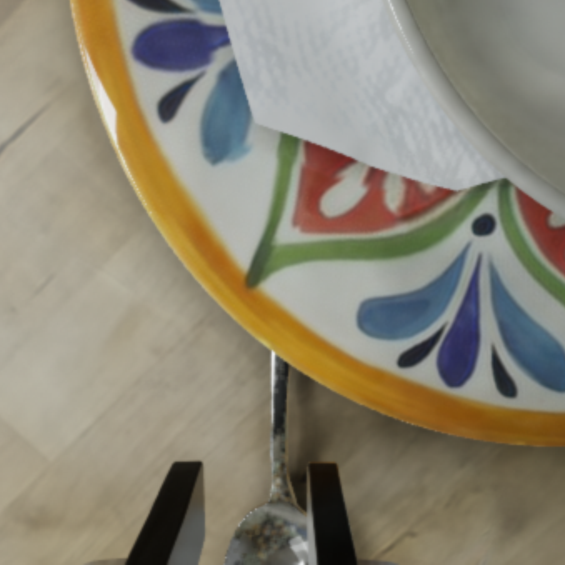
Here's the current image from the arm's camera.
The spot at pixel [34, 562] lies to the gripper's left.
My fingers reach the spot at pixel [204, 185] once I move 0.014 m to the left, 0.076 m up and 0.019 m forward.
Moving straight along its axis, the tool tip reaches the level of the spot at pixel [34, 562] after 0.035 m.
